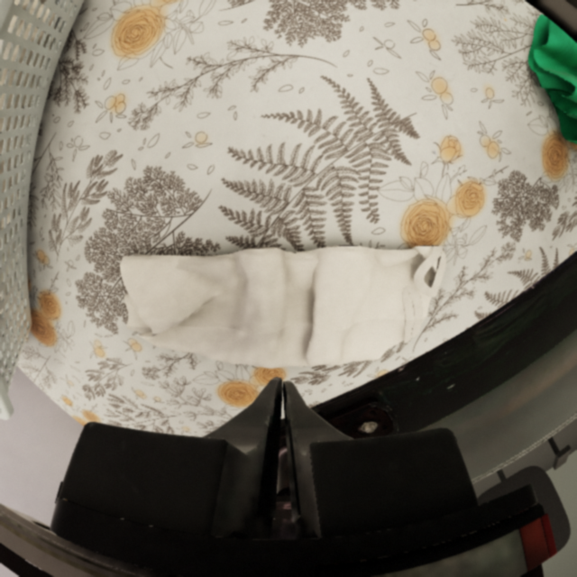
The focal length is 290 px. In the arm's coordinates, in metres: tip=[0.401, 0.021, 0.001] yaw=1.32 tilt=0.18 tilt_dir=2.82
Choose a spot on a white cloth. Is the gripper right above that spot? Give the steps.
White cloth: at (233, 304)
Spot straight below the gripper: (281, 320)
Gap right in the image ≈ -0.031 m
Gap up in the image ≈ 0.004 m
Image right, in the arm's axes = (cos(yaw), sin(yaw)) = (cos(1.32), sin(1.32)) = (0.248, 0.969)
Image up, in the arm's axes = (-sin(yaw), cos(yaw)) = (-0.969, 0.248)
Move = gap right × image right + gap up × image up = -0.031 × (0.248, 0.969) + 0.004 × (-0.969, 0.248) = (-0.012, -0.029) m
New position = tip + move = (0.401, 0.021) + (-0.012, -0.029) = (0.389, -0.008) m
Distance to move = √((-0.012)² + (-0.029)²) = 0.031 m
Lined up (within 0.02 m)? 0.031 ≥ 0.02, so no
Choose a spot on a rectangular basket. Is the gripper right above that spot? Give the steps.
Rectangular basket: at (17, 308)
Spot straight below the gripper: (281, 320)
Gap right in the image ≈ -0.228 m
Gap up in the image ≈ 0.007 m
Image right, in the arm's axes = (cos(yaw), sin(yaw)) = (cos(1.32), sin(1.32)) = (0.248, 0.969)
Image up, in the arm's axes = (-sin(yaw), cos(yaw)) = (-0.969, 0.248)
Move = gap right × image right + gap up × image up = -0.228 × (0.248, 0.969) + 0.007 × (-0.969, 0.248) = (-0.063, -0.219) m
New position = tip + move = (0.401, 0.021) + (-0.063, -0.219) = (0.338, -0.198) m
Distance to move = √((-0.063)² + (-0.219)²) = 0.228 m
Lined up (within 0.02 m)? 0.228 ≥ 0.02, so no
